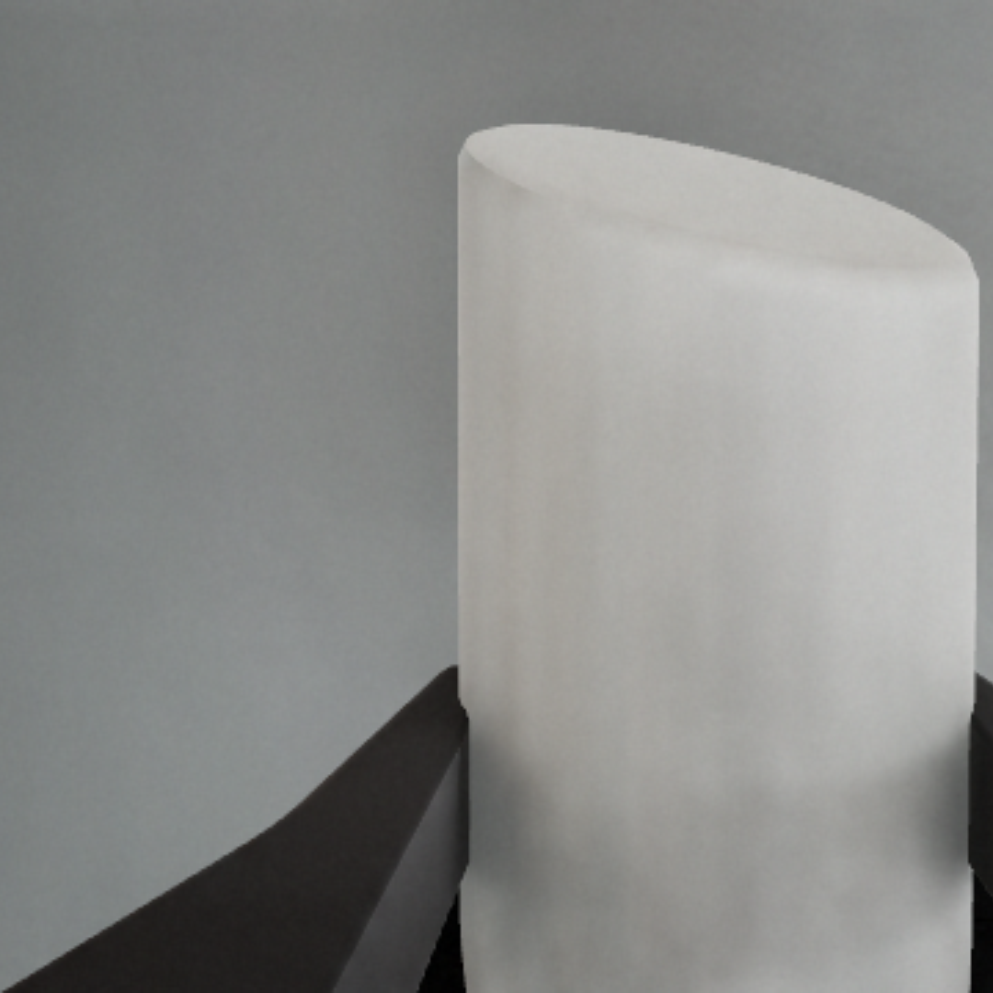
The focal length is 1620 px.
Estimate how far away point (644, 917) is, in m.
0.09
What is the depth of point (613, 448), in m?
0.09
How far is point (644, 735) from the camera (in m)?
0.09
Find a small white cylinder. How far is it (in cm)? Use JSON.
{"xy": [724, 395], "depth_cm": 9.1}
